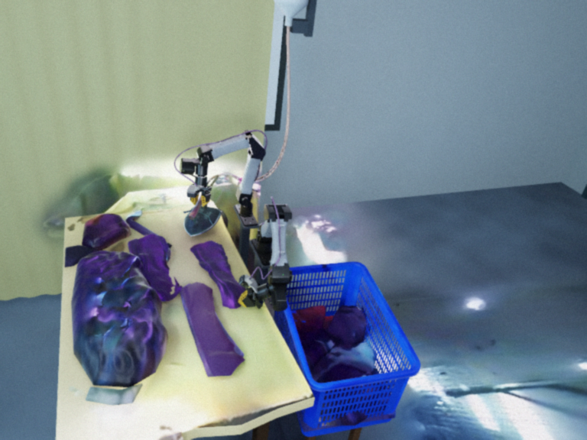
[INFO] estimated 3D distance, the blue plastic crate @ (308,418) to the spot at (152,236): 1.06 metres
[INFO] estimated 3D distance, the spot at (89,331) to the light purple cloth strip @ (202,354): 0.39 metres
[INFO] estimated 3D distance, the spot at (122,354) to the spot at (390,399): 1.00 metres
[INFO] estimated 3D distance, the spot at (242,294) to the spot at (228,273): 0.17 metres
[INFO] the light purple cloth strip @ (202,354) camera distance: 1.70 metres
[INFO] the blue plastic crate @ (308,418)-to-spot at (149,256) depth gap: 0.28 metres
